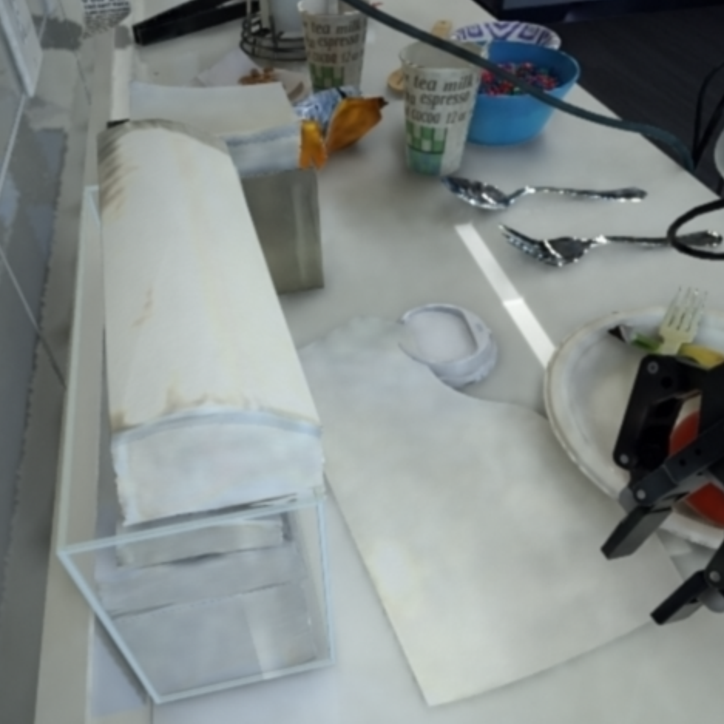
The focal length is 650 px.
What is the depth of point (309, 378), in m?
0.499
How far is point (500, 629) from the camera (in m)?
0.359
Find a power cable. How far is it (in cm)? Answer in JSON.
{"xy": [477, 59], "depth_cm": 60.0}
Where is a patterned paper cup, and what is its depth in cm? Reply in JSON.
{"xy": [433, 71], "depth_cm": 62.4}
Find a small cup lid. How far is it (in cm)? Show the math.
Position in the image: (451, 346)
Edges: (409, 310), (489, 372)
Apparent size = √((489 − 409)² + (372 − 310)²) = 101 px
Real size ≈ 8.3 cm
Depth = focal length × real size / apparent size = 650 × 8.3 / 101 = 53.4 cm
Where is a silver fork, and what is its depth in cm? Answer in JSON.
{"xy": [556, 255], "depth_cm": 59.9}
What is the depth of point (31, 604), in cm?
25.4
